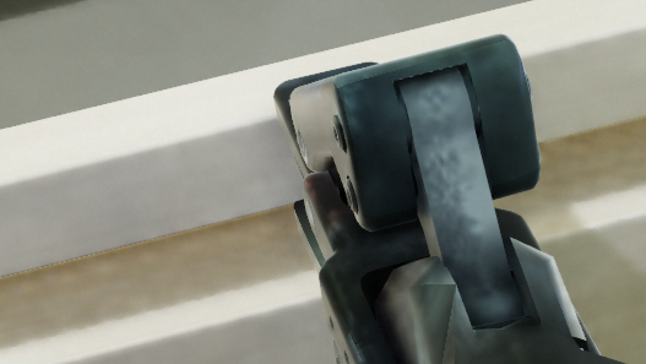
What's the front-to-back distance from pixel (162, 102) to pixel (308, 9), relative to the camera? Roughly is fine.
26 cm
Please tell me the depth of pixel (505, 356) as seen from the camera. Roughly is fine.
33 cm
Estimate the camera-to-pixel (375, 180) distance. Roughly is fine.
34 cm
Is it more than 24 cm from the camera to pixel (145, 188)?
Yep
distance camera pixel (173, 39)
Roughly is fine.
71 cm
